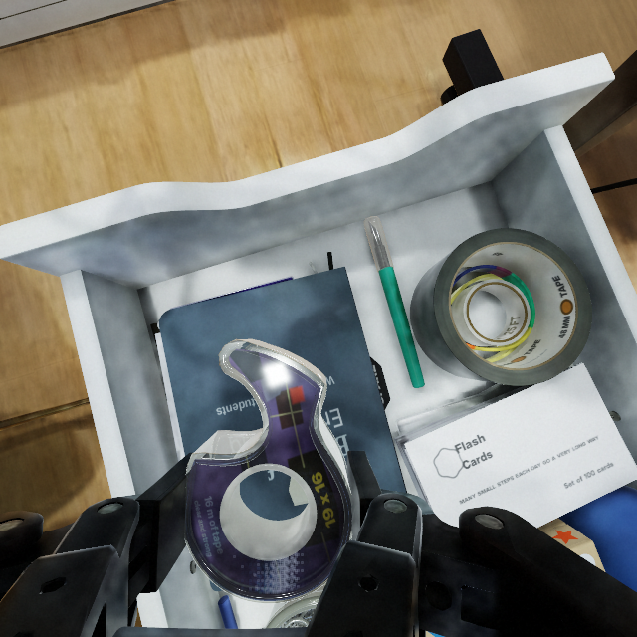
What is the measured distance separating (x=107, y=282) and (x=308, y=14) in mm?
1005

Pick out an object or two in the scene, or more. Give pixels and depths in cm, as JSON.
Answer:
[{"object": "green craft knife", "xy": [389, 292], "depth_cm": 22.9}, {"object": "flash card holder", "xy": [447, 408], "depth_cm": 22.3}, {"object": "tape roll", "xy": [281, 375], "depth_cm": 9.6}]

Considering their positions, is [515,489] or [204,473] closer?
[204,473]

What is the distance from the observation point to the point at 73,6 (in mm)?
751

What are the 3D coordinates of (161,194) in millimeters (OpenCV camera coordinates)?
(-77, -61, 152)

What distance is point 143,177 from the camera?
0.77 meters

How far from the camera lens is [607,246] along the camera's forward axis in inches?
7.33

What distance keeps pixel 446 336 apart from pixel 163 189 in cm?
17.5

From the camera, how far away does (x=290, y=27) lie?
0.82m

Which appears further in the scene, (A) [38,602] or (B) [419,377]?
(B) [419,377]

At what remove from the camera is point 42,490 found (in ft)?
2.26

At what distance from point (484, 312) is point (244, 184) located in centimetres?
19.6

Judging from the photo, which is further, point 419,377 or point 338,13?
point 338,13

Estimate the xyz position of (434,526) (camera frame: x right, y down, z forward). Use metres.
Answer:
(0.027, 0.048, 0.072)

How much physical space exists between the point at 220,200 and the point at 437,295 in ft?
0.45

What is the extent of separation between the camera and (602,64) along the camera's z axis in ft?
0.54

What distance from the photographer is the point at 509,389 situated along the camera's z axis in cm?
22.6

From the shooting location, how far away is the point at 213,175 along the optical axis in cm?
77.1
